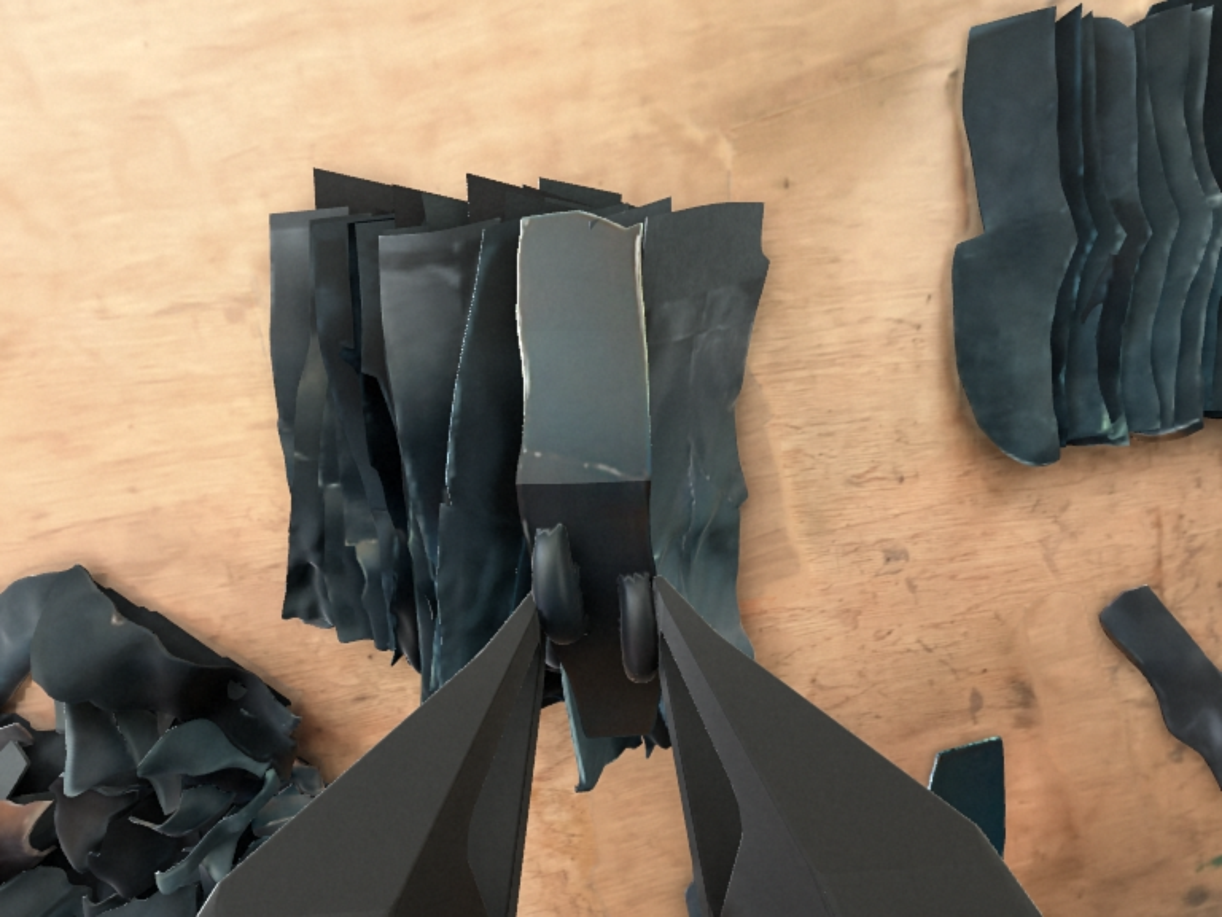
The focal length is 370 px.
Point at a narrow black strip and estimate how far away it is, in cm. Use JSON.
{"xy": [1144, 636], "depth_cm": 22.6}
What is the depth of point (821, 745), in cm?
4.7
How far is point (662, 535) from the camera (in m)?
0.17
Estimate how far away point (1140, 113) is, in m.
0.18
